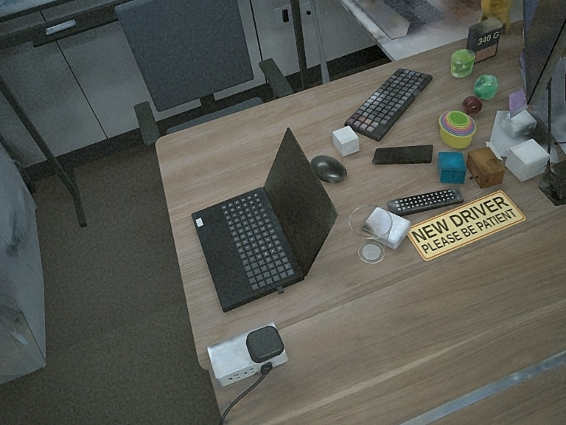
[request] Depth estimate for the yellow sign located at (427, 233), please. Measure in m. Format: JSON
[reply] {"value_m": 1.26}
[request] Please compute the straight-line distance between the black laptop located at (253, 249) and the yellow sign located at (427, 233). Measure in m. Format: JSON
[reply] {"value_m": 0.41}
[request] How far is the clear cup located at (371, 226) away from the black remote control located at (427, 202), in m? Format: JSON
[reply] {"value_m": 0.17}
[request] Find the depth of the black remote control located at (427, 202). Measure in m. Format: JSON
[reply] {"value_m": 1.30}
